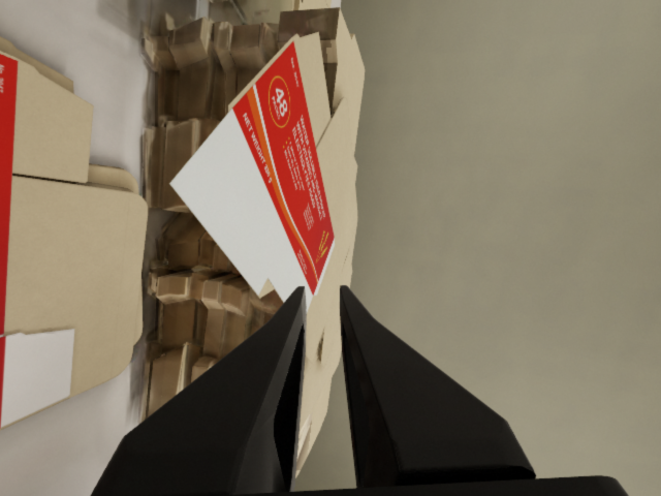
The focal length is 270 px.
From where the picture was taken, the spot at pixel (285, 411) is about 87 mm away.
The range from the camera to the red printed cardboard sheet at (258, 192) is 186 mm.
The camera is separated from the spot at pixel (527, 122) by 1188 mm.
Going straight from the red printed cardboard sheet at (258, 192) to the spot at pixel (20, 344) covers 279 mm.
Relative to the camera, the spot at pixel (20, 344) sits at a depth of 258 mm.
